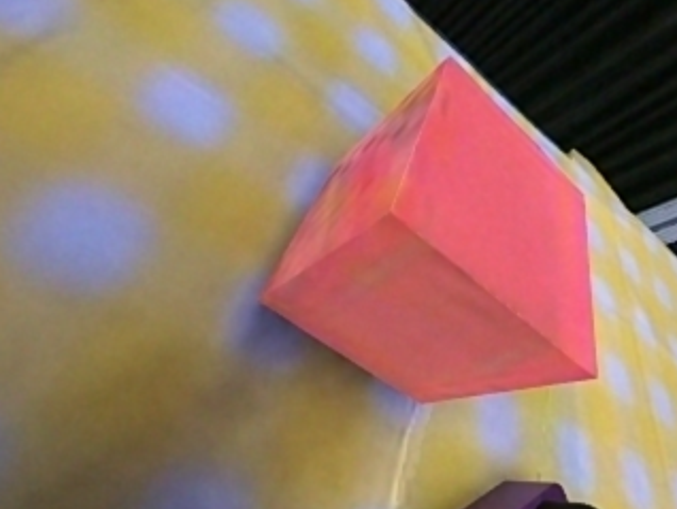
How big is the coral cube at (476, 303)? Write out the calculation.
True span ≈ 9.7 cm
Edge pixels: (338, 160), (555, 385)
Span in pixels = sqrt((555 - 338)^2 + (385 - 160)^2) = 313 px
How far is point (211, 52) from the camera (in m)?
0.149
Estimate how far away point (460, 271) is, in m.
0.083
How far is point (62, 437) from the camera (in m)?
0.083
